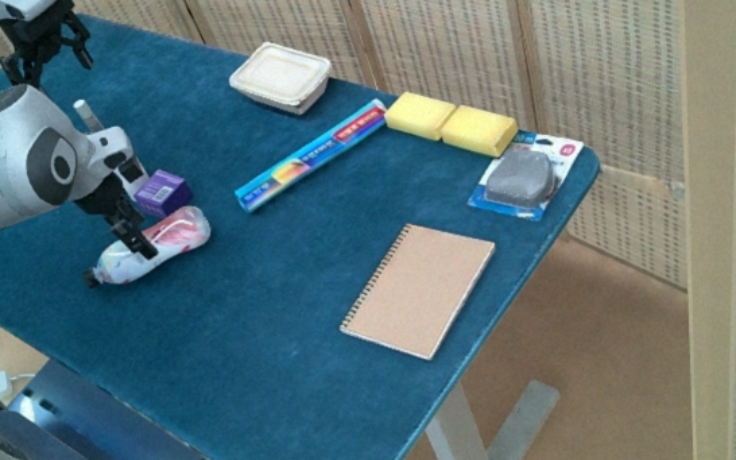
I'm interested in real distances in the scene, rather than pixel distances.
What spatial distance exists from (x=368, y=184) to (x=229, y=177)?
268 millimetres

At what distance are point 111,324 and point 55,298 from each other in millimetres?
140

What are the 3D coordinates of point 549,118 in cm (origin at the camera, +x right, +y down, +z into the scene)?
(39.5, -24.4, 199.3)

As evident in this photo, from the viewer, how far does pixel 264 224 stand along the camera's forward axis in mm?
1515

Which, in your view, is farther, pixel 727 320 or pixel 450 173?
pixel 450 173

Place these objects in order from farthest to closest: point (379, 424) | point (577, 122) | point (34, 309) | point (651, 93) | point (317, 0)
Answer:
point (317, 0)
point (577, 122)
point (651, 93)
point (34, 309)
point (379, 424)

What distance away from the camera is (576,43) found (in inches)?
69.53

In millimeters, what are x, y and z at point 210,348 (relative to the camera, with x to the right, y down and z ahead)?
(-234, 177, 1367)

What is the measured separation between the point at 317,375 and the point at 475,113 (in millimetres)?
514

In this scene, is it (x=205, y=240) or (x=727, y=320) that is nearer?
(x=727, y=320)

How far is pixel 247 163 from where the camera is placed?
5.357 ft

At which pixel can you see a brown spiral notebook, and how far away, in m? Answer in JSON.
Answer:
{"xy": [446, 270], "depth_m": 1.329}

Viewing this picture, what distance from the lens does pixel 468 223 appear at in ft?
4.571

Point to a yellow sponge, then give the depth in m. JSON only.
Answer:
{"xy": [479, 135], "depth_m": 1.463}

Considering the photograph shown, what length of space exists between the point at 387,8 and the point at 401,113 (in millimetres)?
635

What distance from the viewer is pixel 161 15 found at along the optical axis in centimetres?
235.4

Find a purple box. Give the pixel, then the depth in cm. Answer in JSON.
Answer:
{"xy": [162, 185], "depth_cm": 158.6}

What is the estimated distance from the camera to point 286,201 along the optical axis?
1.538m

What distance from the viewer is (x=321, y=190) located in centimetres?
153.2

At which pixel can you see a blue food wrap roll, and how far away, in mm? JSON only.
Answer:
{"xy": [275, 181], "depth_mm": 1526}

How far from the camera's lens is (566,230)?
223.8 centimetres
